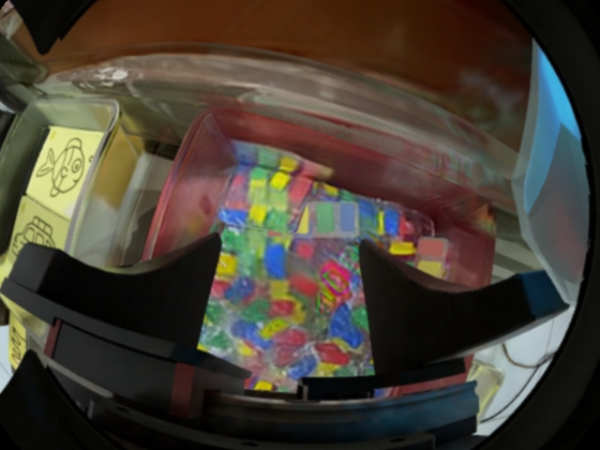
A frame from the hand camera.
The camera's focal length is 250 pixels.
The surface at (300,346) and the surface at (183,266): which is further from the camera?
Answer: surface at (300,346)
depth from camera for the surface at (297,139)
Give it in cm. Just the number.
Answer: 13.9
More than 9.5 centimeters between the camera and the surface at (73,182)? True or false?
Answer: True.
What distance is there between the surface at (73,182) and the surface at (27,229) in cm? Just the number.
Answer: 8.6
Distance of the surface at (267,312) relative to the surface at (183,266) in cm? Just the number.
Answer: 6.7
